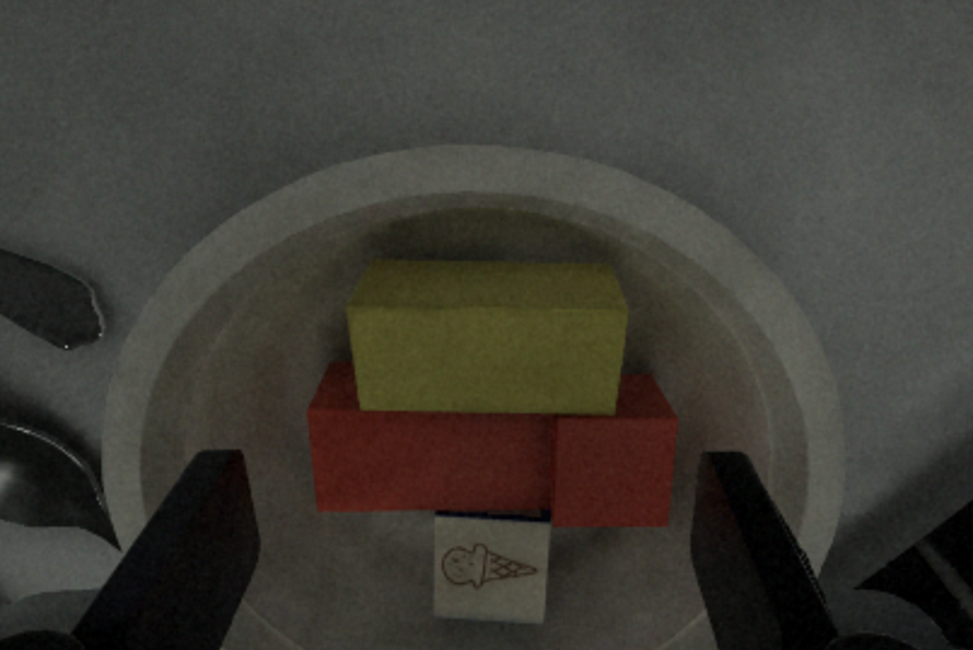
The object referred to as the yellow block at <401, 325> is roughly 0.06 meters long.
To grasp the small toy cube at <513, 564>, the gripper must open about 0.03 meters.
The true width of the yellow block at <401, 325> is 0.04 meters.
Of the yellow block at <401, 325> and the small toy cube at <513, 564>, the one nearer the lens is the yellow block.
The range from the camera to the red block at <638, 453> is 0.17 meters.
